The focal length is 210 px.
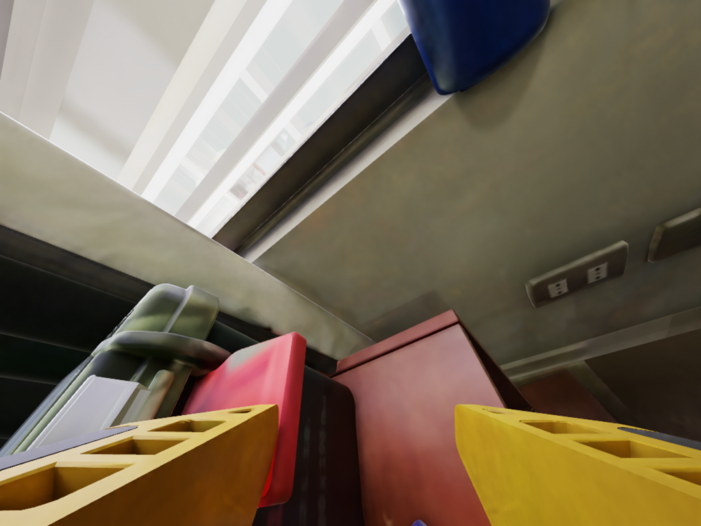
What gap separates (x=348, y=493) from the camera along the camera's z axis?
0.502ft

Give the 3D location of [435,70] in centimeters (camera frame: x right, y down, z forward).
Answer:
(6.4, -14.4, 15.7)

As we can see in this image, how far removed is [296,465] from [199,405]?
0.270 feet

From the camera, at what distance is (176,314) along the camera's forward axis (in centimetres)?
11.4

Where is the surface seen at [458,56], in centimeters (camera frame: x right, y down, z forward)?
(7.2, -13.8, 14.0)

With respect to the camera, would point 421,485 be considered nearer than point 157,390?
No

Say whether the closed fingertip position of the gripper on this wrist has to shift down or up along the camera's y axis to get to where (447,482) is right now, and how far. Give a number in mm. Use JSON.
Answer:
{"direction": "down", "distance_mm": 94}

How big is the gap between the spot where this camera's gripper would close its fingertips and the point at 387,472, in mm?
147

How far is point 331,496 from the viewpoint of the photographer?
14.1 cm

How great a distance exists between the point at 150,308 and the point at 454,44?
24.0 centimetres

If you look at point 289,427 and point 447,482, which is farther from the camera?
point 447,482

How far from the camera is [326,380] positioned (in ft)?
0.639

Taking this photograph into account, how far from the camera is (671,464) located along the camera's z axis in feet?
0.094

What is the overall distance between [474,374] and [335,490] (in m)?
0.129

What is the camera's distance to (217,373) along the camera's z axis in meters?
0.102

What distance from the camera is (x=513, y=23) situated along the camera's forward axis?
12.4 cm

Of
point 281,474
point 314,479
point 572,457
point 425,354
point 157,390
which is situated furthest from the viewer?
point 425,354

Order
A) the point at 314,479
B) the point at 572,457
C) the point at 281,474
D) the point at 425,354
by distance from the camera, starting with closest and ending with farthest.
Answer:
the point at 572,457 < the point at 281,474 < the point at 314,479 < the point at 425,354

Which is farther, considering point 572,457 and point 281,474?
point 281,474

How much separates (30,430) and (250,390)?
0.257 ft

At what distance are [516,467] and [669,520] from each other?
25mm

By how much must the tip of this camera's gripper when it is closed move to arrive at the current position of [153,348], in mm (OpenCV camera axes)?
(-91, -14, 24)

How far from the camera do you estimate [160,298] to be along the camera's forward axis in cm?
11.5

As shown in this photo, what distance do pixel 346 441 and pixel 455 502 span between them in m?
0.082

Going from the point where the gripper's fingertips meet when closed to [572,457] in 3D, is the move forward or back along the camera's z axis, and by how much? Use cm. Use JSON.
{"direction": "back", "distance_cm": 3.5}

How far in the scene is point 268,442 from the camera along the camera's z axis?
6.2 cm

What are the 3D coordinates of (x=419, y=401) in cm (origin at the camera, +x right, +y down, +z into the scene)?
(5.8, 11.6, 17.7)
